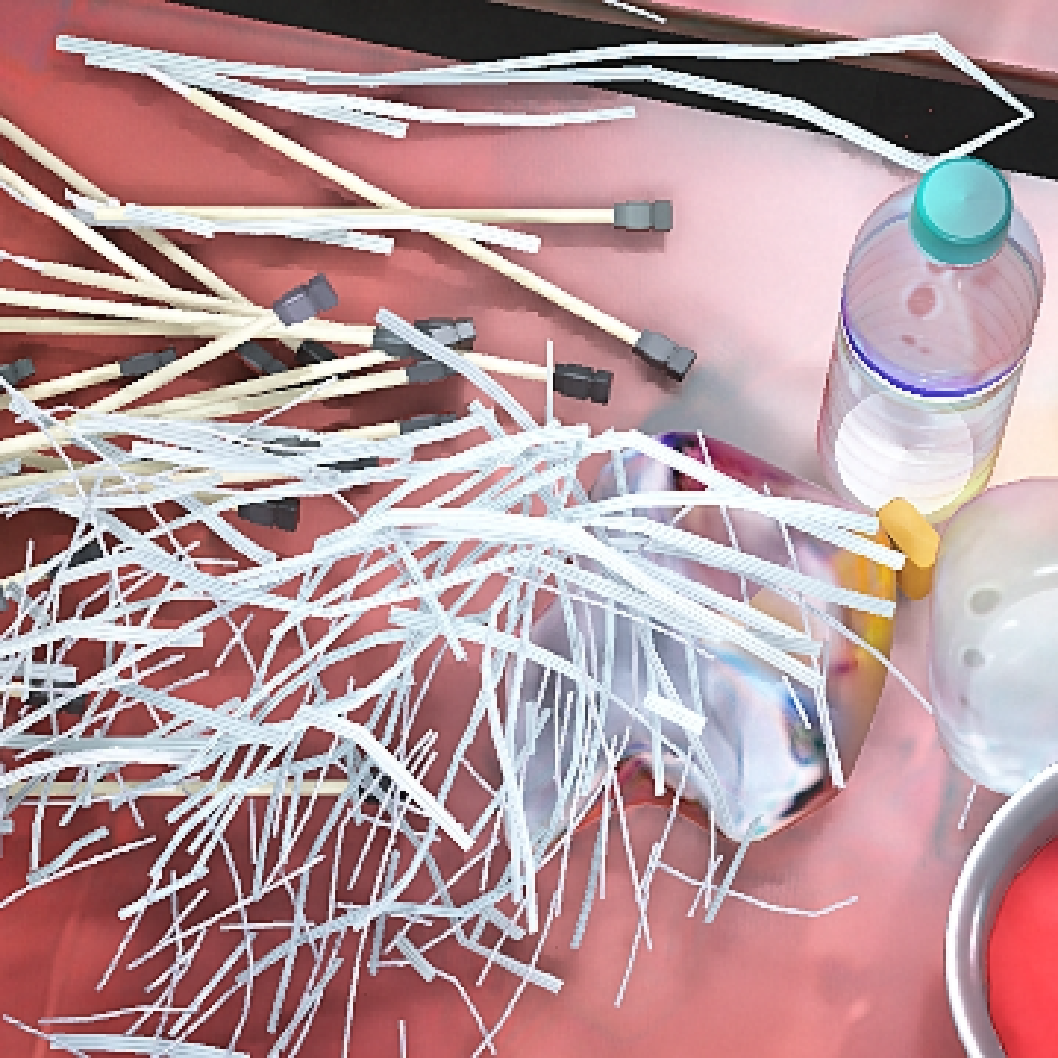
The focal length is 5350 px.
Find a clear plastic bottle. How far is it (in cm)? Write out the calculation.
Pixel: (886, 427)
Edge pixels: (834, 334), (1019, 379)
Apparent size = sqrt((1019 - 834)**2 + (379 - 334)**2) = 190 px
Real size ~ 6.4 cm
Depth = focal length * real size / apparent size = 5350 * 6.4 / 190 = 180.2 cm
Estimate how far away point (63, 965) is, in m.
1.85
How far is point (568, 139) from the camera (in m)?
1.97
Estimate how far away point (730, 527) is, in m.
1.84
